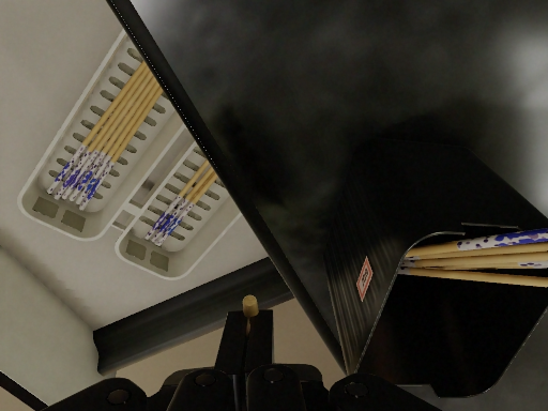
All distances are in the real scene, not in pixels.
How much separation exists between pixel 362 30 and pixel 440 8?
0.052 metres

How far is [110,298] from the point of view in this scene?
0.693 metres

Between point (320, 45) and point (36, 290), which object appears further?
point (36, 290)

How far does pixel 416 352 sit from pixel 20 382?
43.6 cm

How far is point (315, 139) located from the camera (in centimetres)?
36.9

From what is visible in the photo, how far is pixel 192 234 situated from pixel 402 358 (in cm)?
33.8

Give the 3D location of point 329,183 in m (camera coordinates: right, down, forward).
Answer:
(0.043, -0.017, 0.393)

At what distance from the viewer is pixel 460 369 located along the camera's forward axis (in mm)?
378

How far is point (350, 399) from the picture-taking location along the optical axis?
0.104 meters

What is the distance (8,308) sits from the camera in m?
0.588

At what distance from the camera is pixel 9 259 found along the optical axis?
624 mm

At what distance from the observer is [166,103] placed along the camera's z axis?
53.4cm

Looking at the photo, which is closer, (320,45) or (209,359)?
(320,45)

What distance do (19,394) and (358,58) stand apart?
1.692 feet

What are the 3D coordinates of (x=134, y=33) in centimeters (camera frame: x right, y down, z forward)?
(-8.7, -10.7, 31.3)

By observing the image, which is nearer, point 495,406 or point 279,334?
point 495,406

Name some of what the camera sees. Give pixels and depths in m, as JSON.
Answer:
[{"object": "chopstick", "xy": [155, 99], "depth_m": 0.523}]

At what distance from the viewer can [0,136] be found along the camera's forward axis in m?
0.538
